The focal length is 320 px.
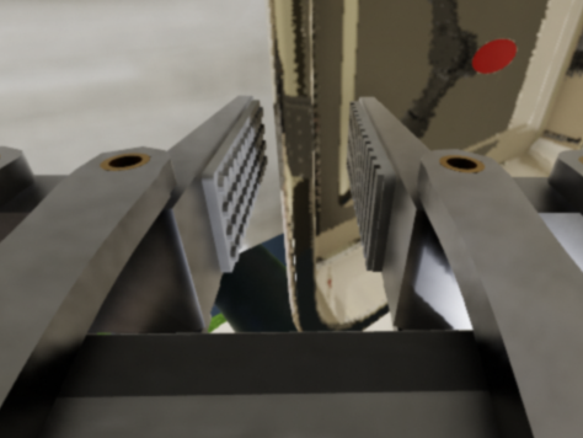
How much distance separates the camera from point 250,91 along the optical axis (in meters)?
0.162

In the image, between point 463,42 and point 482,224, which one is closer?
point 482,224

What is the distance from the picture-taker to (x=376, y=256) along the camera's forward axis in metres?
0.062

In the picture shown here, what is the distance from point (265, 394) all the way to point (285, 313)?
522 mm

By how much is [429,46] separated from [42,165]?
0.516 feet

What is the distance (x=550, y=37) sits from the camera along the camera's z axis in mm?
199

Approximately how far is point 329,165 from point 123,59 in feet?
0.299

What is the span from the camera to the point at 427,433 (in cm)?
1.9

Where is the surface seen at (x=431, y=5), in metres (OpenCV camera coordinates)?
(0.058, -0.087, 0.128)

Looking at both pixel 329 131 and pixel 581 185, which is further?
pixel 329 131

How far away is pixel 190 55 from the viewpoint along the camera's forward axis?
0.148 metres

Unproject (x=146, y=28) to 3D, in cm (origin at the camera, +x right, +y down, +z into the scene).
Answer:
(-6.2, -8.3, 15.0)

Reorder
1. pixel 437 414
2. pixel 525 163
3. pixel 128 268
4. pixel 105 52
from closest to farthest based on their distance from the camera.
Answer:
pixel 437 414
pixel 128 268
pixel 105 52
pixel 525 163

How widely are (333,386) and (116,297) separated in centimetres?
4.2

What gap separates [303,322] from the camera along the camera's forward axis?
11.7cm

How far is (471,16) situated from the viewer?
0.145 m

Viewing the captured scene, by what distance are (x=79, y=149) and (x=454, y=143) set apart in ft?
0.605

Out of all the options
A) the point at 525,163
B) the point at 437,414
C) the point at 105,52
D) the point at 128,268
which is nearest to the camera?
the point at 437,414

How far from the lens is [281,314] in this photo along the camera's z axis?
0.526 metres

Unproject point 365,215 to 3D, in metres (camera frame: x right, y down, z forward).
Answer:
(0.016, -0.001, 0.068)

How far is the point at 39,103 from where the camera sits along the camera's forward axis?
12.4 centimetres

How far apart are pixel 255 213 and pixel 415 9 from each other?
102 mm

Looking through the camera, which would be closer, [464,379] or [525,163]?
[464,379]
